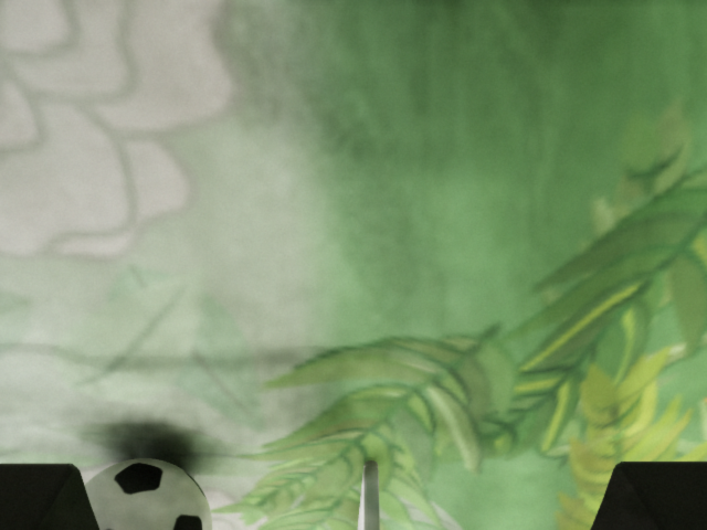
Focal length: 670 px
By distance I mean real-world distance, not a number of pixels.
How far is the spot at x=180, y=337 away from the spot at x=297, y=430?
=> around 3.7 cm
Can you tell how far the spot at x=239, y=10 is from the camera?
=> around 8.6 cm
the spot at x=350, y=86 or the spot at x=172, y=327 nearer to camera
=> the spot at x=350, y=86
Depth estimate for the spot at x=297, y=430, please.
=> around 15.5 cm
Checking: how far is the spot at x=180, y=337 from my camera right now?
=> around 13.7 cm
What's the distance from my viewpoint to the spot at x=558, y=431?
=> around 15.0 cm
